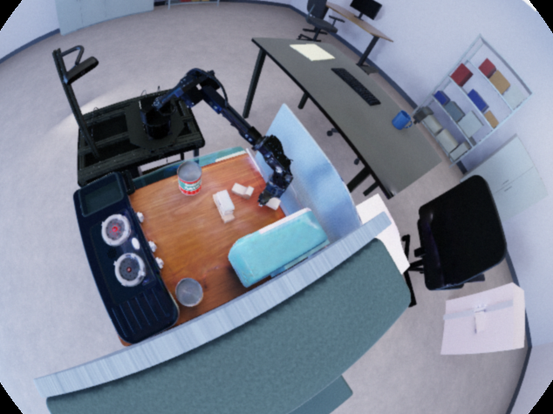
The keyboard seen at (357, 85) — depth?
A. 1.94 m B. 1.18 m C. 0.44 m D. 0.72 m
B
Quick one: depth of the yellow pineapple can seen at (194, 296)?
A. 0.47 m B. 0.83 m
A
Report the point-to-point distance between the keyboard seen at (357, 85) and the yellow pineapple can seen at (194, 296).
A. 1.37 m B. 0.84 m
A
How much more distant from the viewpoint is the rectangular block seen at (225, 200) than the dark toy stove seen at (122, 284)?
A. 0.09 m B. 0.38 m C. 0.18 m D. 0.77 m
C
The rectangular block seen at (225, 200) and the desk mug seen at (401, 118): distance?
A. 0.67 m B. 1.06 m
B
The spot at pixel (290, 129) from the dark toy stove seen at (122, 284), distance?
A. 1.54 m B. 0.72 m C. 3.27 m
B
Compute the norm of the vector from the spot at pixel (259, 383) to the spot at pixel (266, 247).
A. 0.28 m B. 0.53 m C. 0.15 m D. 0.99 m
A
